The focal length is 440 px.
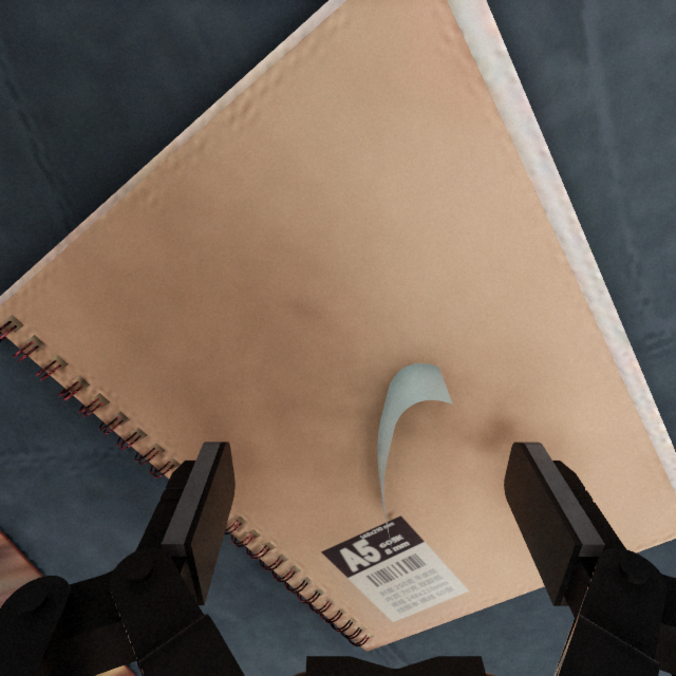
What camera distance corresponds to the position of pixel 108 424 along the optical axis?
145 millimetres

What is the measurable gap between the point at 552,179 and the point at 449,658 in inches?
4.27

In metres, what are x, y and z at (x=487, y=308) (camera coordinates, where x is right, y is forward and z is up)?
(0.043, 0.126, 0.008)

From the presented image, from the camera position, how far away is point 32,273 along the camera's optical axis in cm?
12.3

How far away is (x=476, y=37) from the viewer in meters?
0.098

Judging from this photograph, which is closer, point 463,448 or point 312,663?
point 312,663

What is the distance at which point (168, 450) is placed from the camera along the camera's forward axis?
15.0 centimetres

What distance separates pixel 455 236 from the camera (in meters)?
0.117

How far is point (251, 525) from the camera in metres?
0.167

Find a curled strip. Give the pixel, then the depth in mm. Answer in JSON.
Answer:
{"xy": [402, 387], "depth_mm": 127}

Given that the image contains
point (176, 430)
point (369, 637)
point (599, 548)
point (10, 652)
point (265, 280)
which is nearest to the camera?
point (10, 652)

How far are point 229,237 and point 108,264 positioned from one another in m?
0.035

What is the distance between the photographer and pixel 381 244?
0.387 ft

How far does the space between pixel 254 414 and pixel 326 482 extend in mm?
38

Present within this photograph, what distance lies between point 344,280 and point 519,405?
7.1 centimetres

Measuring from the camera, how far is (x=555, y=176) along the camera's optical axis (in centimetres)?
11.1

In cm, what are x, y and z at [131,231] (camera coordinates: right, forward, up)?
(-5.5, 11.7, 2.8)

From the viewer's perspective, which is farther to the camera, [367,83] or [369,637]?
[369,637]
